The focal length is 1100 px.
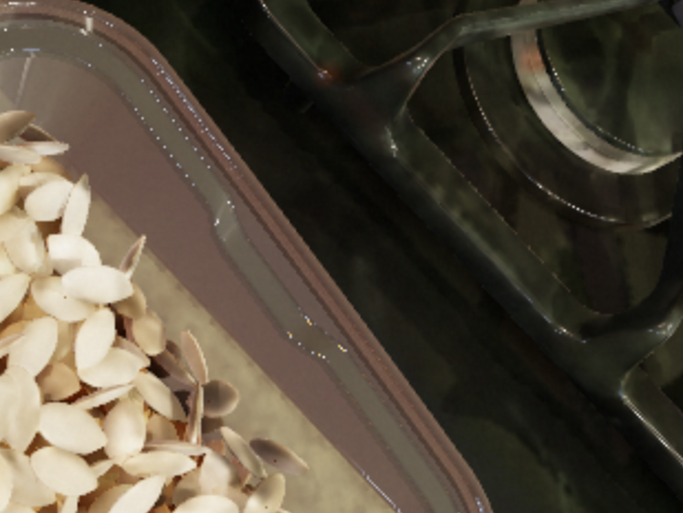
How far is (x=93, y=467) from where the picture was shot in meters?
0.252

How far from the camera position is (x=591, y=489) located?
1.152 ft

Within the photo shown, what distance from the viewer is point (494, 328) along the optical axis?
1.160 feet

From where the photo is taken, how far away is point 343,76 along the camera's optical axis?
319 mm

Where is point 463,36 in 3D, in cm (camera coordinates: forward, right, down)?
(31.6, 3.5, -6.3)

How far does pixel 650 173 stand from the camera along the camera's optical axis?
0.401 m

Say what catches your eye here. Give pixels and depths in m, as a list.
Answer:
- black stove grate [328,74]: 0.318 m

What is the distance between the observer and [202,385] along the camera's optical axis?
0.917 ft

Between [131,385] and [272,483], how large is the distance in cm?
4.2

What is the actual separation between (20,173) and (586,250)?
0.205m

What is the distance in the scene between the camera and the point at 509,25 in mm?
323

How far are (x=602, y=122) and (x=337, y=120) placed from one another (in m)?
0.099

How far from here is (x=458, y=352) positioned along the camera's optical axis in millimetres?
344

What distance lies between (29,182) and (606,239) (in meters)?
0.213

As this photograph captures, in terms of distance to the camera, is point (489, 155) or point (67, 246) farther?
point (489, 155)

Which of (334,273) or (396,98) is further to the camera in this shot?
(334,273)

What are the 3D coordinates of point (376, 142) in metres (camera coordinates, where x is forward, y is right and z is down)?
(0.320, 0.010, -0.033)

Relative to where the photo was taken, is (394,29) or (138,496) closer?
(138,496)
